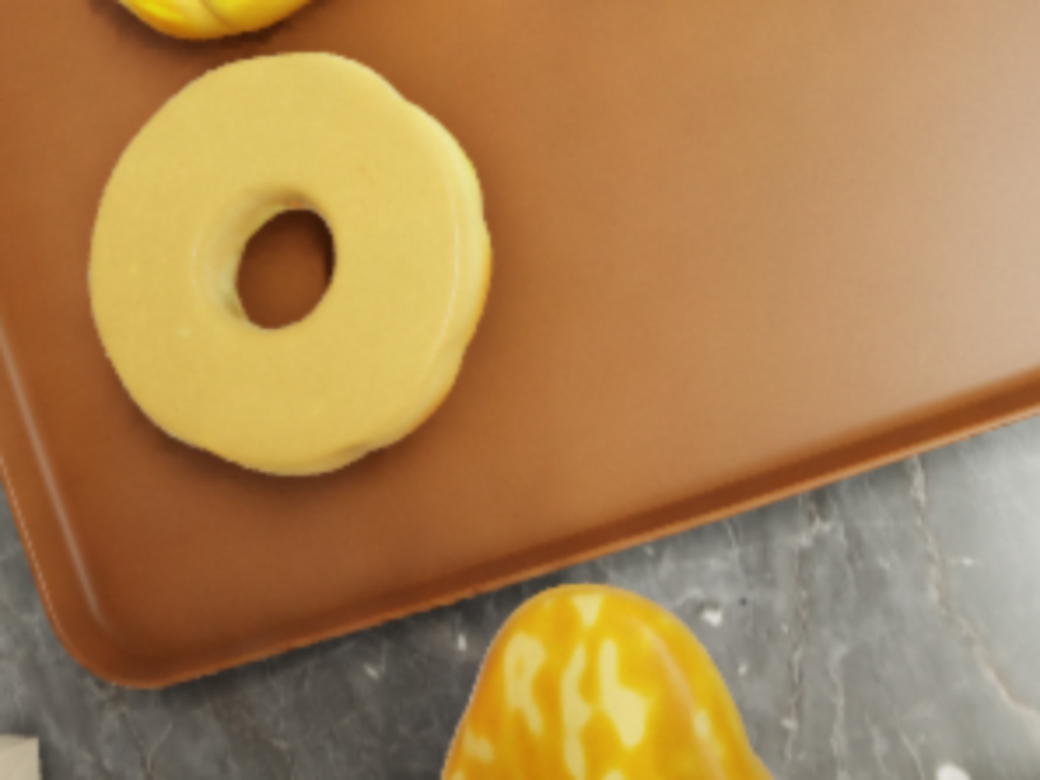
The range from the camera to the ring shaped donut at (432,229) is 19.2 centimeters.
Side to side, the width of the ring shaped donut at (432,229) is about 10.1 centimeters.
